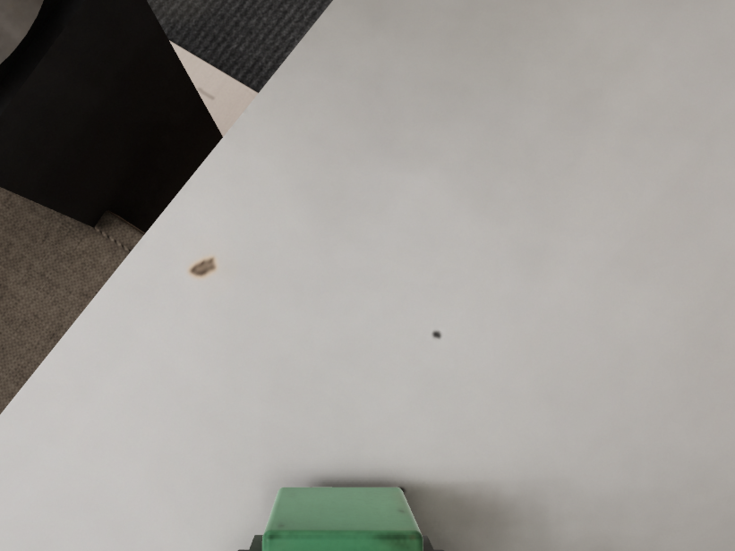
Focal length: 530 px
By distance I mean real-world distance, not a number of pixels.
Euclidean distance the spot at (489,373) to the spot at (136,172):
32cm
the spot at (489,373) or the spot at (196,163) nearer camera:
the spot at (489,373)
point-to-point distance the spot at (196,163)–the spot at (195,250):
32cm
